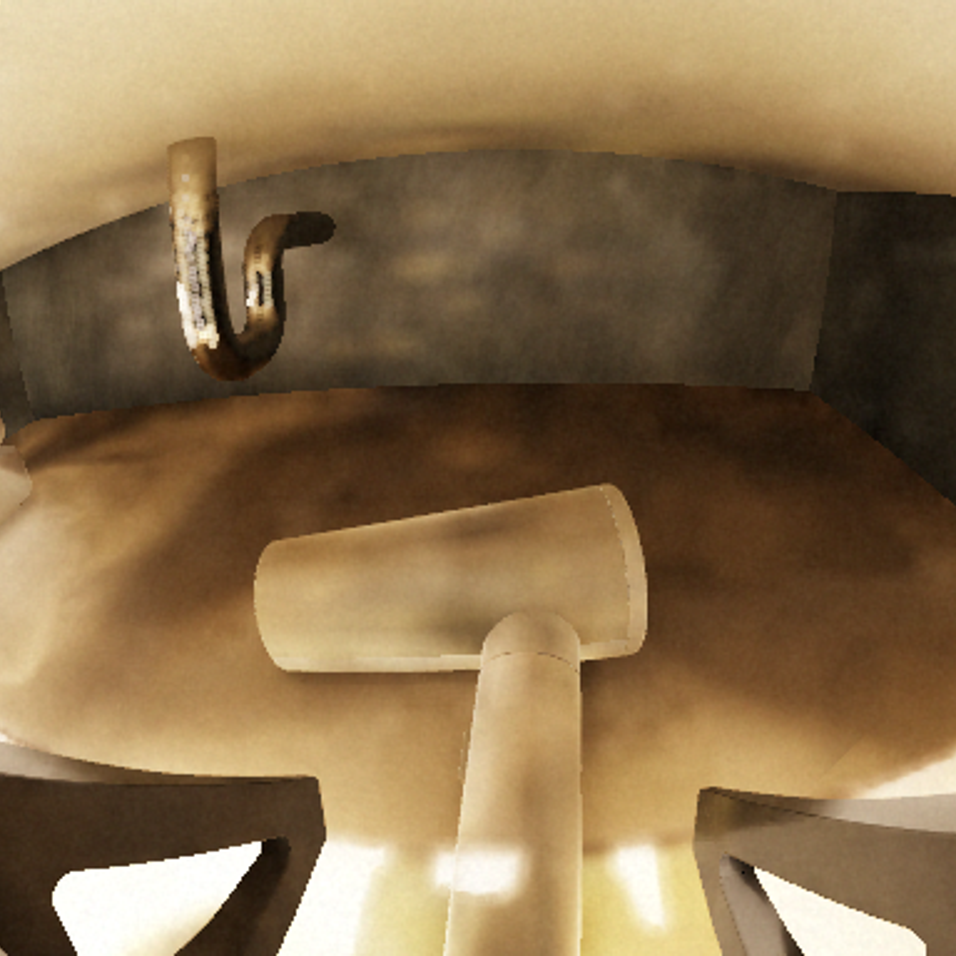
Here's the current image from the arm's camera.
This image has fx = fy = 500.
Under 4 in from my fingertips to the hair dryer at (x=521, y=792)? yes
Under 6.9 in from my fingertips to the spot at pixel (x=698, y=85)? no
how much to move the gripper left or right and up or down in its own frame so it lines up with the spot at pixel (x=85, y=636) left 9.8 in; down 0.5 in
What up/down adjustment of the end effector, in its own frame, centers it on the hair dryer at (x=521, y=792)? down 0.6 in
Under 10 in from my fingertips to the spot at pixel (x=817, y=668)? yes
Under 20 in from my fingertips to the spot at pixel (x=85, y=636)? yes
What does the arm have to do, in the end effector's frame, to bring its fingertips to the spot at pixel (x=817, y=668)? right 5.3 in; down 0.4 in; forward 4.9 in
